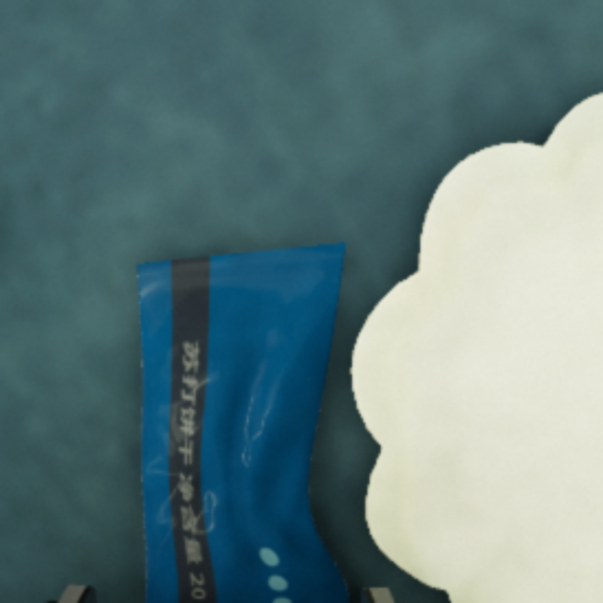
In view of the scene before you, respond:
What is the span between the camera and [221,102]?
19.4cm

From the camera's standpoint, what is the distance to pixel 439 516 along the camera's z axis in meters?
0.19

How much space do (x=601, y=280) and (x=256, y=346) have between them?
0.10m

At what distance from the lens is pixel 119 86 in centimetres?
19.4

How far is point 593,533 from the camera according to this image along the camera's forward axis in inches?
7.76

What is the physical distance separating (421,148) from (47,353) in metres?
0.12

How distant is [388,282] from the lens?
19.7 cm

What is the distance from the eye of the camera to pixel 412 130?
0.640 ft

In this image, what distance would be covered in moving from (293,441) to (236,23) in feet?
0.39

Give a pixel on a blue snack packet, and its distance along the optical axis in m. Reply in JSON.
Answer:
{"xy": [203, 564], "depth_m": 0.183}

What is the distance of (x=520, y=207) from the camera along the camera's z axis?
0.19m

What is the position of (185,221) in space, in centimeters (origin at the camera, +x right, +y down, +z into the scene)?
(-3.2, -2.3, 19.5)

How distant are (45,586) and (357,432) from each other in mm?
109

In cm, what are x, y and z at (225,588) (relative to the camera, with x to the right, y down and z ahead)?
(-2.0, 7.9, 18.3)

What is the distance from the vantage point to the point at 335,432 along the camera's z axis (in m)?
0.20
